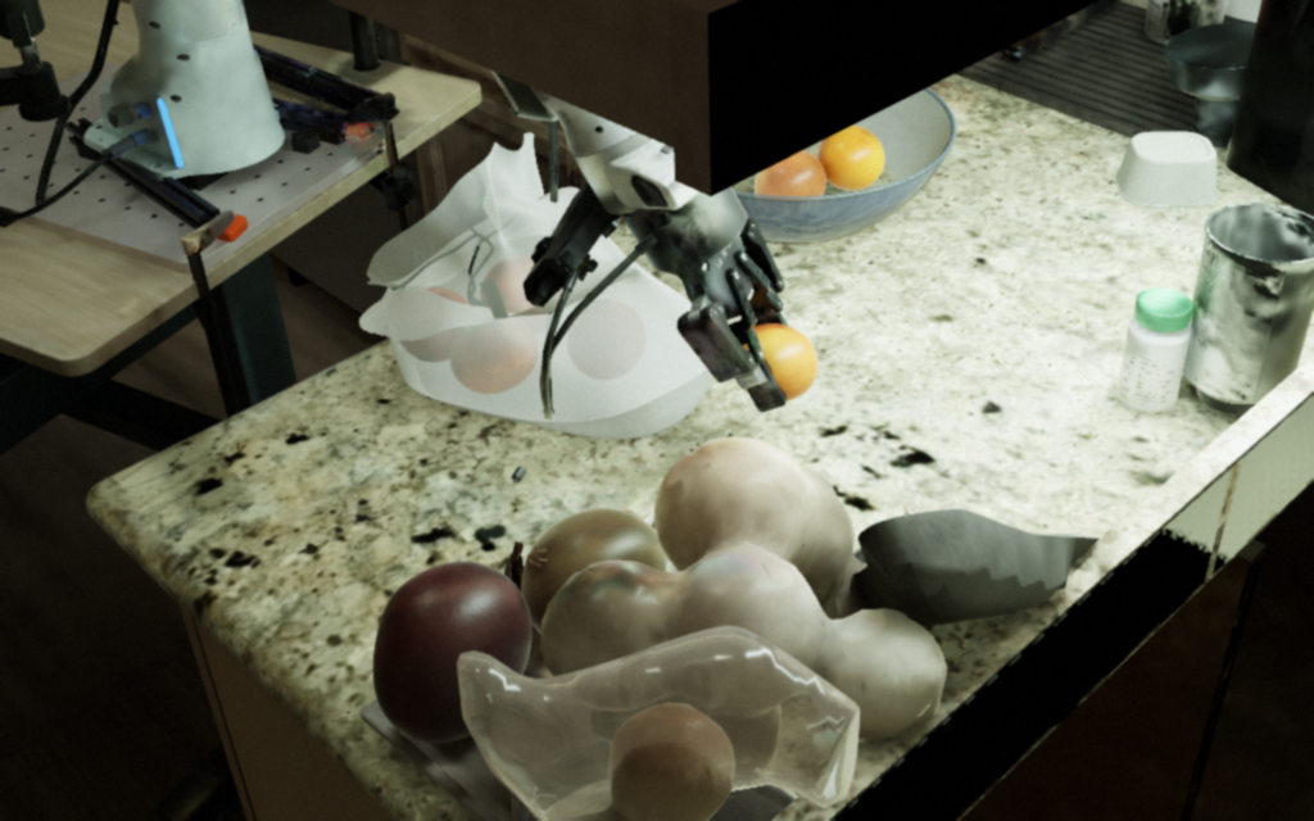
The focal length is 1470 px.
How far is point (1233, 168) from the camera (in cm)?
144.3
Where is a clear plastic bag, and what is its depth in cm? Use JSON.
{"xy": [616, 738], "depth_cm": 69.1}
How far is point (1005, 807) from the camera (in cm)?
138.1
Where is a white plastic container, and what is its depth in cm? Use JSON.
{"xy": [1190, 160], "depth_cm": 137.4}
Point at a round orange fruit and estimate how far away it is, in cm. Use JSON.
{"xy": [792, 367], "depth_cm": 102.9}
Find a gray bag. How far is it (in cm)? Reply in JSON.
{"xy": [960, 559], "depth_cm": 75.4}
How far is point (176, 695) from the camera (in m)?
2.17
